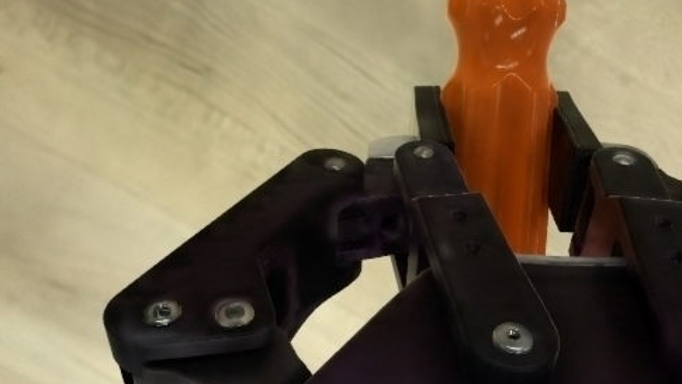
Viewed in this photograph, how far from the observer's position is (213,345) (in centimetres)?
8.3

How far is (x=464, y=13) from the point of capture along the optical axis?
0.484 feet

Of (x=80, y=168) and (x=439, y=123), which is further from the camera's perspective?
(x=80, y=168)

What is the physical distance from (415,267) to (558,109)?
0.225 feet

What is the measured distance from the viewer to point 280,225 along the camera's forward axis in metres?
0.10

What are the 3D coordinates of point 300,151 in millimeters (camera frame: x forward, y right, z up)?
(224, -15, 15)

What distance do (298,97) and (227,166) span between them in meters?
0.04

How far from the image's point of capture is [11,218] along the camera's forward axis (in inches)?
9.19

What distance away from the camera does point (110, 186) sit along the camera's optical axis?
22.9 centimetres

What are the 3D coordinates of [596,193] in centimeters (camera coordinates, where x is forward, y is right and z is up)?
(11.8, 5.1, 0.0)

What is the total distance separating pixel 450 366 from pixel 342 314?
0.16m

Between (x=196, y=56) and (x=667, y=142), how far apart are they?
0.17 metres

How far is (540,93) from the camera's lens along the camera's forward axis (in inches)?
5.59

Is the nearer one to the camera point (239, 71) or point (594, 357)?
point (594, 357)

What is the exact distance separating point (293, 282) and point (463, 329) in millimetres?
41

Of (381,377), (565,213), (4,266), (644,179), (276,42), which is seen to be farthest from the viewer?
(4,266)

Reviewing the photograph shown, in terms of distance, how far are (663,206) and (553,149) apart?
0.05 meters

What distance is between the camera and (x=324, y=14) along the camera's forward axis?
0.21 m

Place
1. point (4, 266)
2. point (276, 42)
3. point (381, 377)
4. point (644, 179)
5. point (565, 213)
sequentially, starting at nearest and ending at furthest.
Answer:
1. point (381, 377)
2. point (644, 179)
3. point (565, 213)
4. point (276, 42)
5. point (4, 266)

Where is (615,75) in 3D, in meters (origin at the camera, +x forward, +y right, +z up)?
(0.213, 0.098, 0.042)

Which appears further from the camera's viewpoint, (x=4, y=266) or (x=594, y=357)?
(x=4, y=266)

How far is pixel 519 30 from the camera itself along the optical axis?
142mm

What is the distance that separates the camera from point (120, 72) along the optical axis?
0.22 meters
